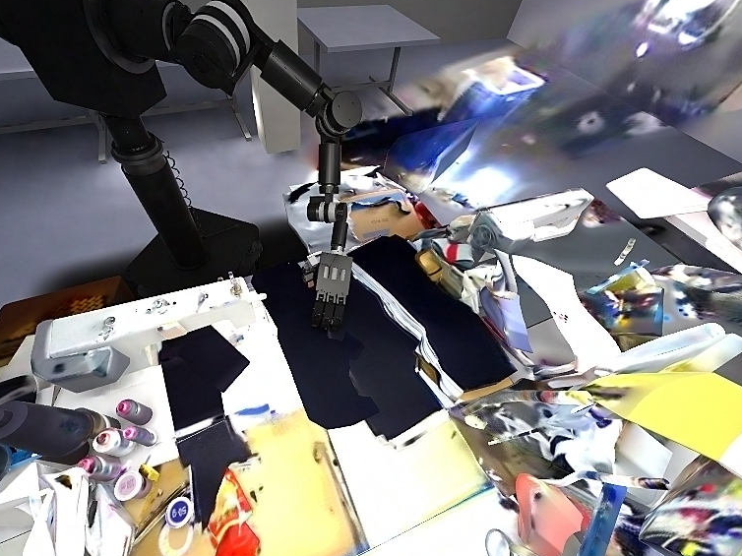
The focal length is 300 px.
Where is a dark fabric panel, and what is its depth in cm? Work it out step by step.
Pixel: (290, 303)
Edge pixels: (285, 261), (354, 424)
Size in pixels = sqrt((354 - 285)**2 + (424 - 261)**2) = 177 px
Actual size ~ 65.7 cm
Distance = focal length * actual size / size in pixels = 300 * 65.7 / 177 = 111.4 cm
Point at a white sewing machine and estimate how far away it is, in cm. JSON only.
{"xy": [245, 322], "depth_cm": 99.5}
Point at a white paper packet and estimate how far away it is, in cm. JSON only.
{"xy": [115, 528], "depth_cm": 71.2}
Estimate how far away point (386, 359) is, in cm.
103.0
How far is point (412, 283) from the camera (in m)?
1.199
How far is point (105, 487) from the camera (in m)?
0.763
